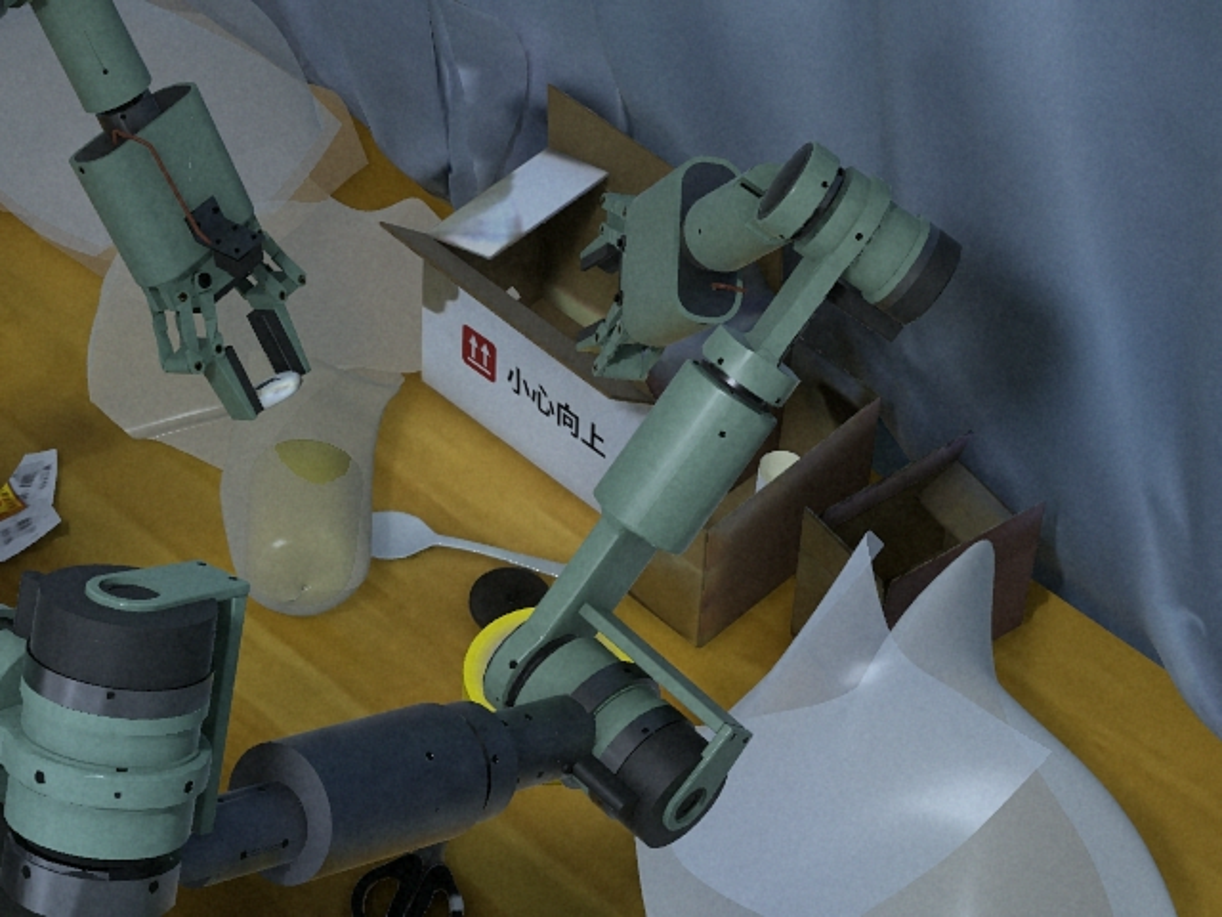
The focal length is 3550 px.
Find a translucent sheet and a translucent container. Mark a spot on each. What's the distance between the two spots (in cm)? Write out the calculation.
Translucent sheet: at (856, 736), depth ~ 216.3 cm
Translucent container: at (319, 553), depth ~ 234.3 cm
Offset in the image plane ~ 35.8 cm
Depth offset = 234.3 - 216.3 = 18.0 cm
Distance = sqrt(offset in the image plane**2 + depth offset**2) = sqrt(35.8**2 + 18.0**2) = 40.1 cm
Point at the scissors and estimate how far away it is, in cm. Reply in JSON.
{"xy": [432, 854], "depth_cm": 225.4}
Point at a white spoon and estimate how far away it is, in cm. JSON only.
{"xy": [386, 543], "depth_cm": 243.2}
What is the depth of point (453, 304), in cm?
244.8
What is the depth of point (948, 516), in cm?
236.5
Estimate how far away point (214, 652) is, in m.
1.693
